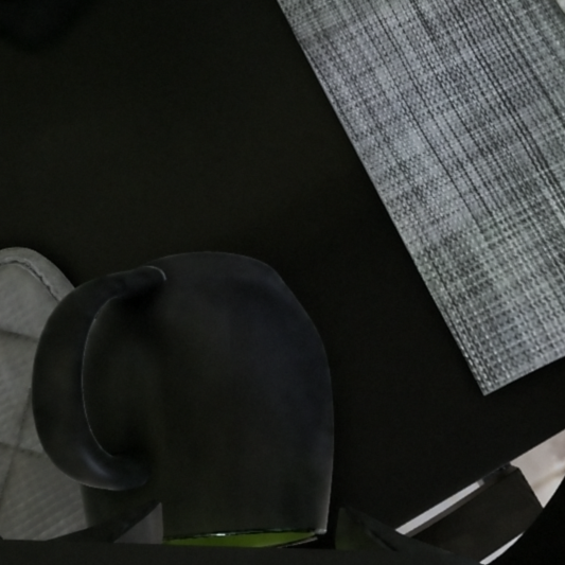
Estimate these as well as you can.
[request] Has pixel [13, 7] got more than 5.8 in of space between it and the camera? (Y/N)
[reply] Y
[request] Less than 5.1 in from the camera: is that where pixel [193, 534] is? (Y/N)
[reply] N
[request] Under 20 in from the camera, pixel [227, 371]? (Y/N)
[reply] Y
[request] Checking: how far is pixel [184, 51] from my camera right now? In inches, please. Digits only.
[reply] 14.2
